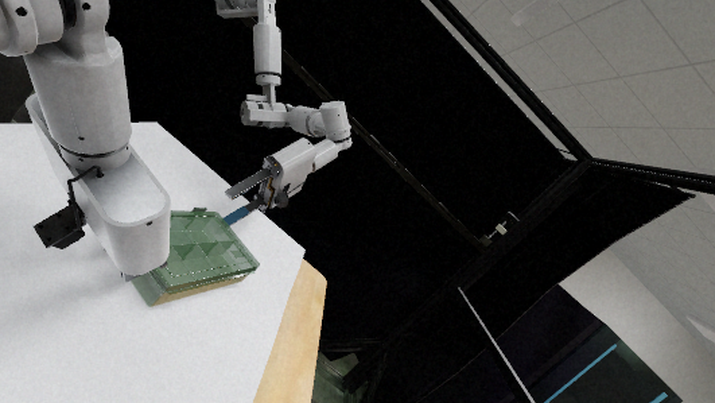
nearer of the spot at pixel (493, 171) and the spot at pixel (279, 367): spot at pixel (279, 367)
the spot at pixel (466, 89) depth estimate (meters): 1.66
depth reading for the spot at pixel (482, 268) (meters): 1.56
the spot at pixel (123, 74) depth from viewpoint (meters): 0.24
